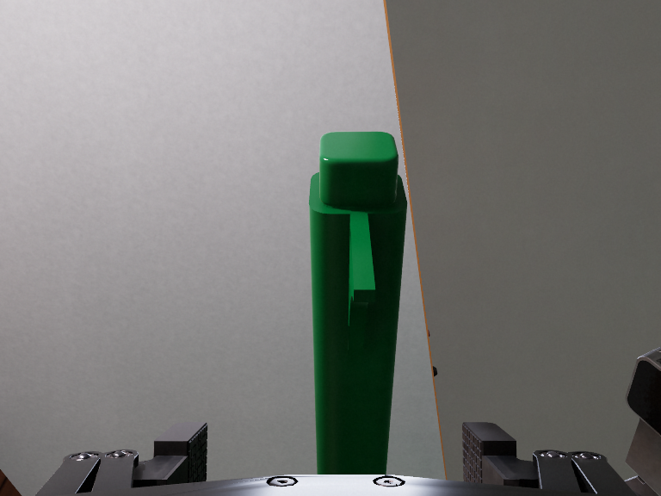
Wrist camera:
[request] Robot, how far are your fingertips from point column 651, row 480 in metres? No need to be exact. Format: JSON
[reply] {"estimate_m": 0.28}
[request] Robot, how far are your fingertips from point column 366, row 387 in metres? No need to be exact. Format: JSON
[reply] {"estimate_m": 0.03}
[request] Robot, how far are your fingertips from point column 337, row 408 in metres? No need to be exact. Format: JSON
[reply] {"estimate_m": 0.03}
